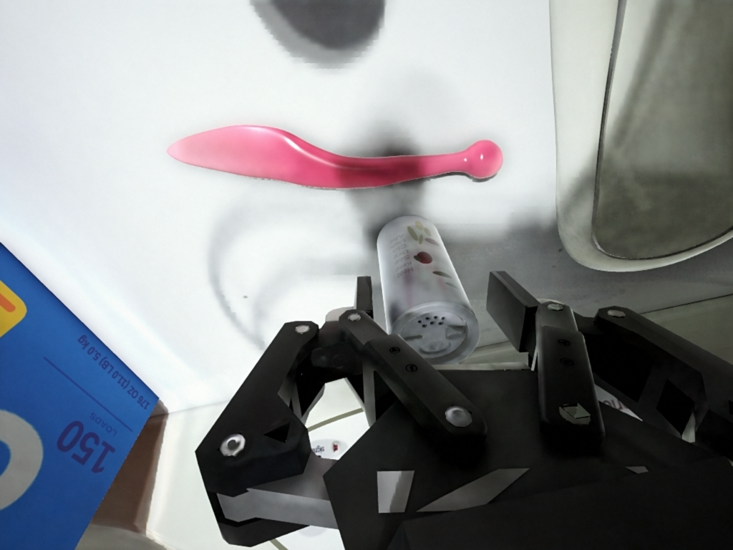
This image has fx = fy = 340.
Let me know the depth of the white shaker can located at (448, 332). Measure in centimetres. About 15.4 cm from the camera.
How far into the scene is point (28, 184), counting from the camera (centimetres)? Roughly 20.0 cm from the viewpoint.
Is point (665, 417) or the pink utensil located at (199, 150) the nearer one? Point (665, 417), it seems.
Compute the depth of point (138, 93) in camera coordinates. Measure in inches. That's 6.9 in.
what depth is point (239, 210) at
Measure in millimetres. About 211 mm from the camera.
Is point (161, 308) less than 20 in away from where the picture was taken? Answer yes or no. yes
